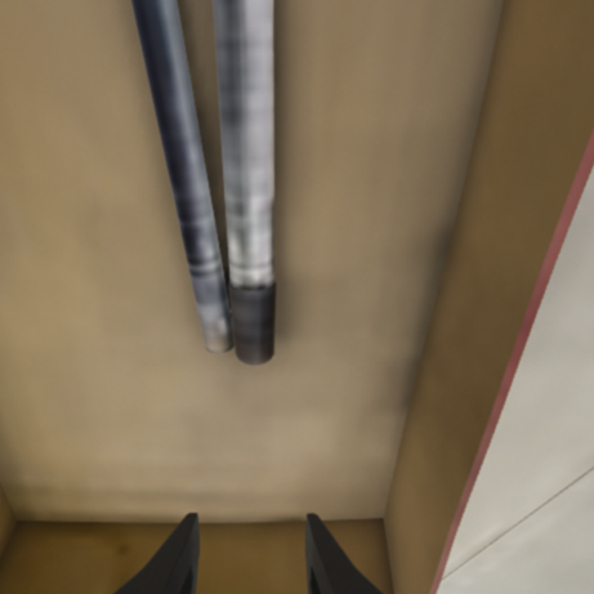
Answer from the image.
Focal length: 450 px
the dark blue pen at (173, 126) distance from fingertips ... 12.9 centimeters
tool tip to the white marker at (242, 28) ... 14.7 centimeters
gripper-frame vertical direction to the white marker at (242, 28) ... up
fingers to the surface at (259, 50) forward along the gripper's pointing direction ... 4.4 centimeters
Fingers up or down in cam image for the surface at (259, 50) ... up
